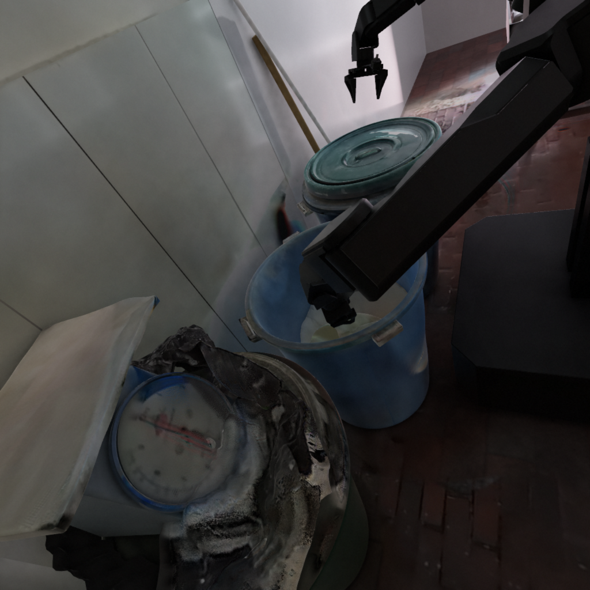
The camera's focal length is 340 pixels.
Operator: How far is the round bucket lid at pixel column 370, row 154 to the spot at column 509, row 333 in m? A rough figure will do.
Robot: 0.67
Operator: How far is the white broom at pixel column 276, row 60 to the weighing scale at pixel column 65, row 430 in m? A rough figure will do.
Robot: 1.19
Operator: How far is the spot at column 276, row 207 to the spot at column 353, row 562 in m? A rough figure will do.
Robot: 1.04
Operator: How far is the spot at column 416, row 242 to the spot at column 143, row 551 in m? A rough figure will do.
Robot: 0.61
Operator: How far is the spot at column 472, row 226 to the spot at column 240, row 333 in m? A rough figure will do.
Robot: 0.87
